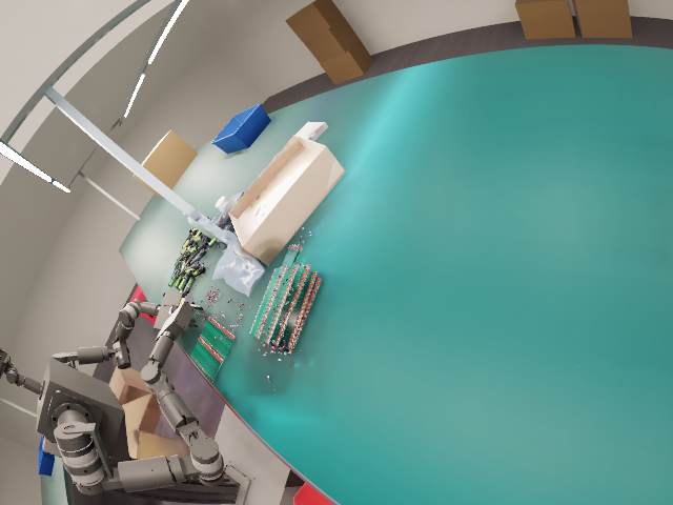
**Question:** Am I right that the surface at <501, 431> is closer to the camera than the green board at <211, 354>, or not? (Y/N)
**Answer:** Y

**Question:** distance from the translucent plastic bag at <242, 262> to the beige box at <298, 204>? No need to be exact. Say it as you would aloud.
**Answer:** eleven inches

**Question:** Estimate the distance from the camera to the beige box at <298, 204>. No need to be exact. Say it as you would aloud.
**Answer:** thirty-seven inches

